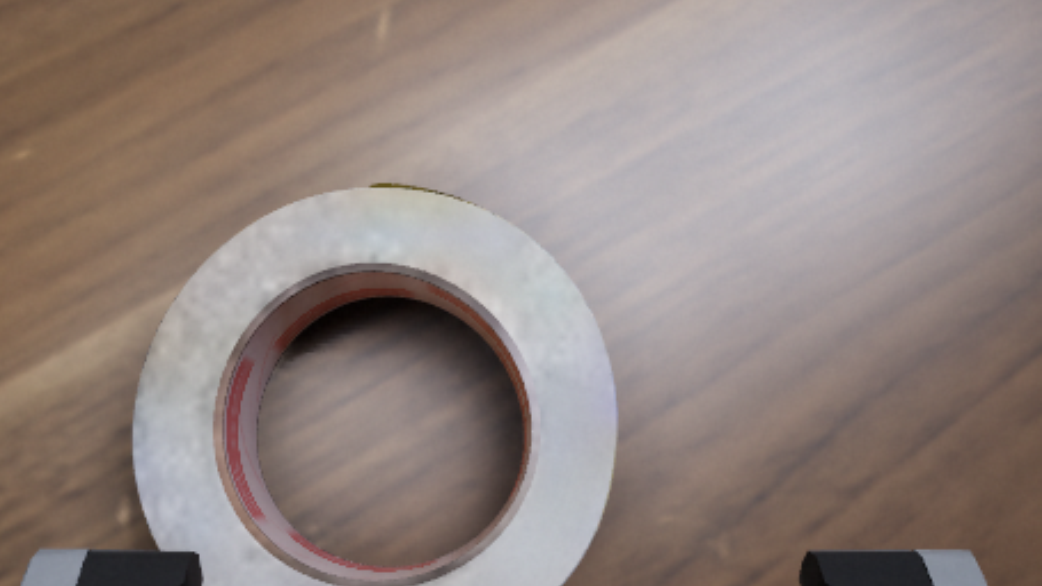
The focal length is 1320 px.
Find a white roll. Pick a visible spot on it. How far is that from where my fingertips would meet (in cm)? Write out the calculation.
Where the fingertips would meet: at (500, 585), depth ≈ 12.8 cm
White roll: at (330, 248), depth ≈ 18.3 cm
Ahead = object depth - fingertip depth = 18.3 - 12.8 = 5.5 cm
Right of the fingertips ≈ -2.2 cm
Down from the fingertips ≈ -3.4 cm
Total distance = √(ahead² + right² + down²) = √(5.5² + (-2.2)² + (-3.4)²) = 6.8 cm
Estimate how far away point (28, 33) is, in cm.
21.9
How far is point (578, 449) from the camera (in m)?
0.178
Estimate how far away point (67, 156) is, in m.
0.215
